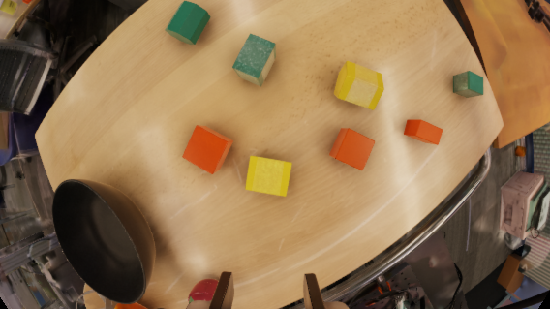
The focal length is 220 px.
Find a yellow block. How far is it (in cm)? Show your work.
Position in the image: (269, 173)
Opposite edges: (248, 172), (289, 179)
Span in the image = √((289 - 248)² + (179 - 172)²) = 42 px
Physical span ≈ 3.8 cm
Distance from the camera = focal length · physical span / span in the image = 220 · 3.8 / 42 = 19.9 cm
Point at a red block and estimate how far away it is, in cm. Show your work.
Position in the image: (204, 145)
Opposite edges: (198, 166), (215, 131)
Span in the image = √((215 - 198)² + (166 - 131)²) = 39 px
Physical span ≈ 3.9 cm
Distance from the camera = focal length · physical span / span in the image = 220 · 3.9 / 39 = 22.0 cm
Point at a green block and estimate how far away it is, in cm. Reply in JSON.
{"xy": [182, 27], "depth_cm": 19.5}
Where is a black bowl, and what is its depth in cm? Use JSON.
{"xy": [106, 219], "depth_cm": 23.4}
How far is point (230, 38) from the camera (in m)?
0.230
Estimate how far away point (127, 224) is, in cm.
17.4
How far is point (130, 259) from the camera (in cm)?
23.1
